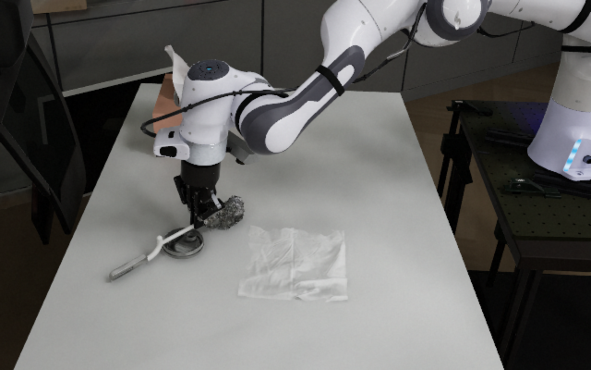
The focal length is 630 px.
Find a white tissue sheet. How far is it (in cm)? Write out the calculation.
Position in the image: (267, 277)
Edges: (250, 262), (345, 266)
Size in the image = sqrt((345 - 250)**2 + (266 - 262)**2) = 95 px
Real size ~ 18.8 cm
Depth = focal length * real size / size in the image = 630 * 18.8 / 95 = 124.7 cm
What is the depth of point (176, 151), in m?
1.13
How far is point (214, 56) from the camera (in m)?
2.68
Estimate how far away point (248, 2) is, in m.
2.64
